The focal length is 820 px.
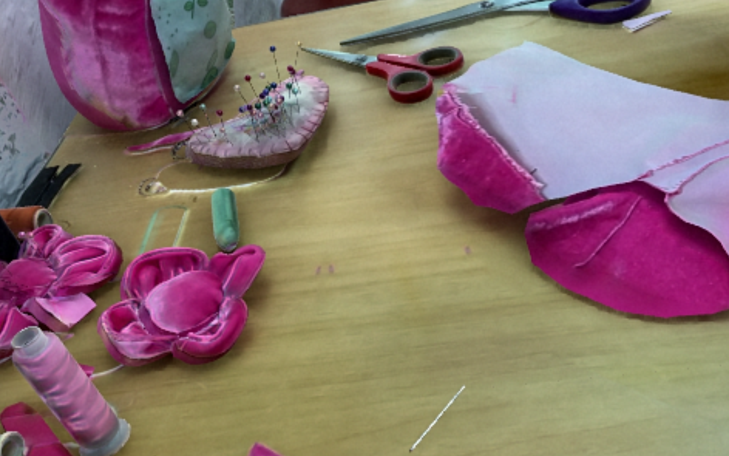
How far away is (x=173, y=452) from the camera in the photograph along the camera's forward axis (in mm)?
343

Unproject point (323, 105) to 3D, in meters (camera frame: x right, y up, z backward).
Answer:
(-0.025, 0.075, -0.509)

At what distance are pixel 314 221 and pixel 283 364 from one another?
0.331 ft

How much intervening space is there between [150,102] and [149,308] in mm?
208

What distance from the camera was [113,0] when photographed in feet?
1.658

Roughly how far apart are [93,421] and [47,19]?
0.927 ft

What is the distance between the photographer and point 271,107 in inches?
18.42

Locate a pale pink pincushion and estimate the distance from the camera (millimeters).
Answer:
[247, 146], 492 millimeters

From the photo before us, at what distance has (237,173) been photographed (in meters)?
0.503

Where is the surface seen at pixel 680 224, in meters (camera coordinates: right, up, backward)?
(0.136, 0.001, -0.343)

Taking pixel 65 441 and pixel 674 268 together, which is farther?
pixel 65 441

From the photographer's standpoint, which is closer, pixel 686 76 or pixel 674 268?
pixel 674 268

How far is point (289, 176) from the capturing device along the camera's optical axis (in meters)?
0.485

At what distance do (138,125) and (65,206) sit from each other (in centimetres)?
8.0

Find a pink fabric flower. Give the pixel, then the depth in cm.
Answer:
(172,282), 40.4 cm

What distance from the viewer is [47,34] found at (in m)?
0.537

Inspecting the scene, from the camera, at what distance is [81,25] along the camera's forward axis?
50.5 cm

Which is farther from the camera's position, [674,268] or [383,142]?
[383,142]

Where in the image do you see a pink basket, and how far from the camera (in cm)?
[108,10], 50.7 cm

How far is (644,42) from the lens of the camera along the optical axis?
1.629 ft

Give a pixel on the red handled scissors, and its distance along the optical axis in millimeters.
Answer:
(394,68), 537 millimeters
